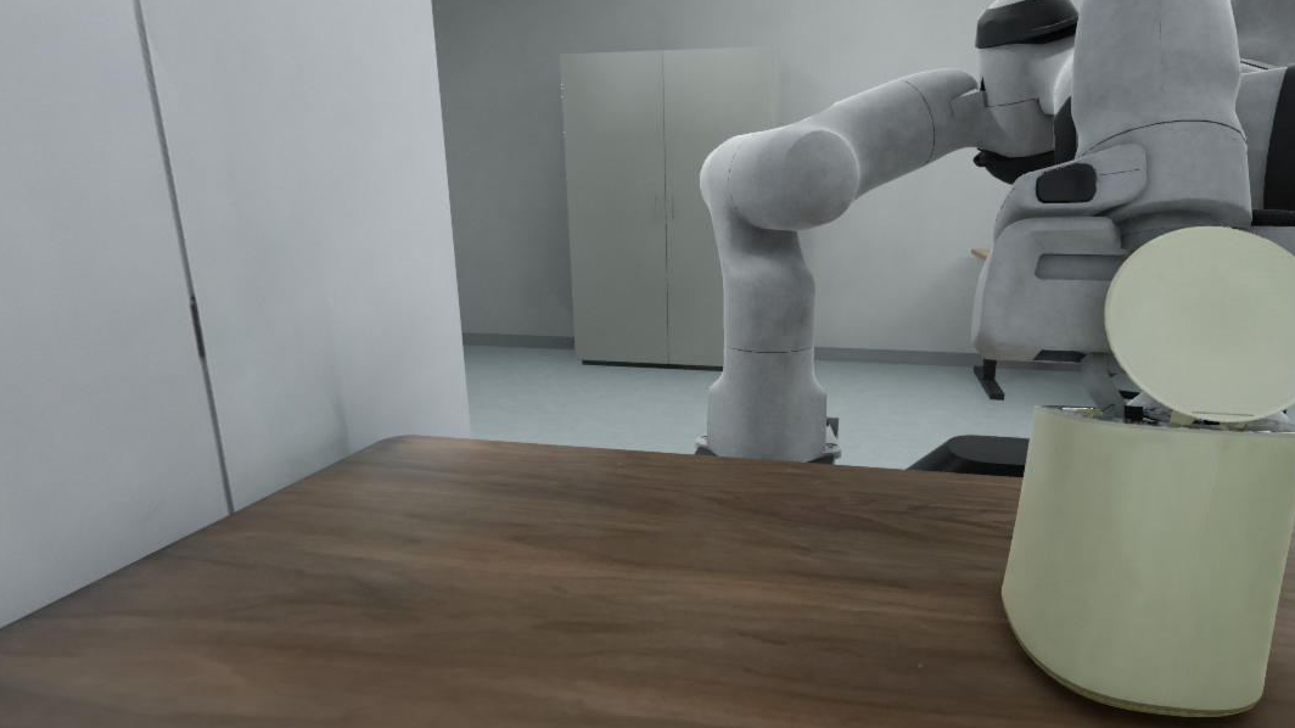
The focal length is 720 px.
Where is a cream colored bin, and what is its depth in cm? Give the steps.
Pixel: (1162, 565)
Edges: (1116, 702), (1215, 226)
Size in the image = √((1215 − 1116)² + (702 − 226)²) = 486 px
Actual size ≈ 25.0 cm
Distance from the camera = focal length × actual size ÷ size in the image = 720 × 25.0 ÷ 486 = 37.0 cm
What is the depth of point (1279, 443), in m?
0.33
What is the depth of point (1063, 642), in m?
0.40
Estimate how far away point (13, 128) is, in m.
0.46
